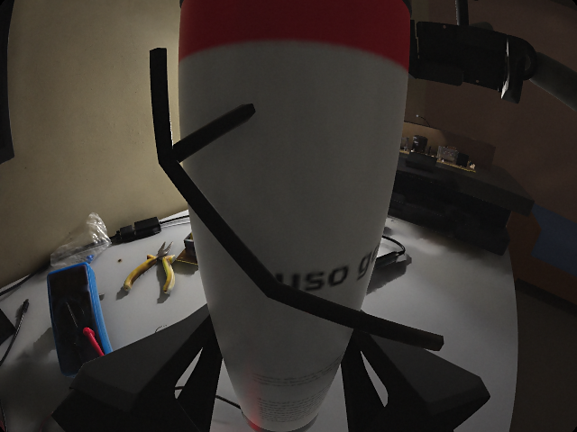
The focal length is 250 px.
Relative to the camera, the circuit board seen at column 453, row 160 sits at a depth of 447mm.
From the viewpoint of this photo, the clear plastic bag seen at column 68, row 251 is 310mm away.
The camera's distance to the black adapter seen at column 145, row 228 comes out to 412mm.
